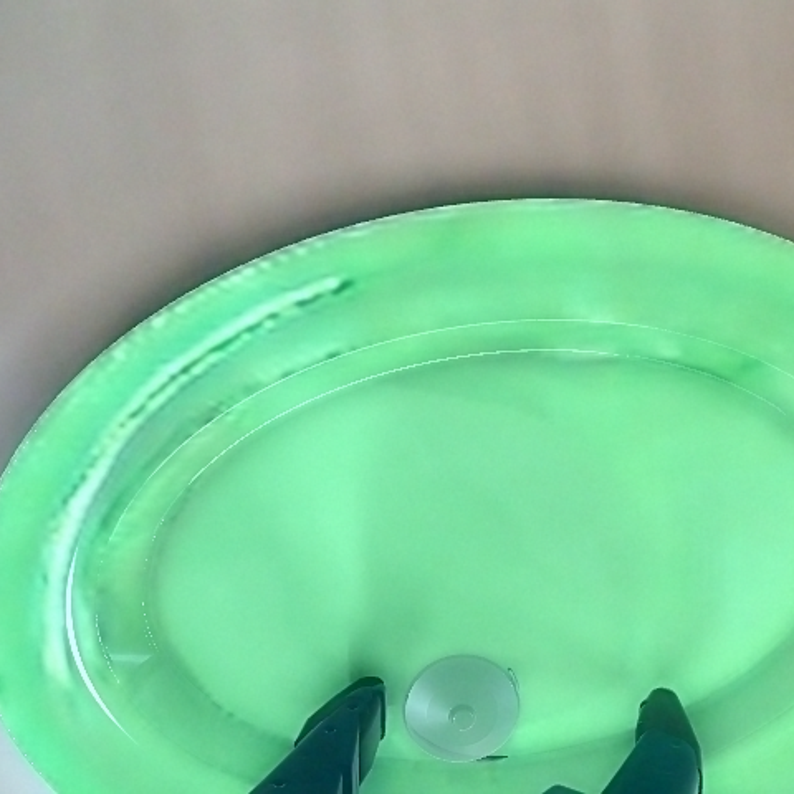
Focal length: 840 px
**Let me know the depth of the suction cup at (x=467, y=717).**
19.1 cm.

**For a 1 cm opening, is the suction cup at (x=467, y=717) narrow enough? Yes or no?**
No.

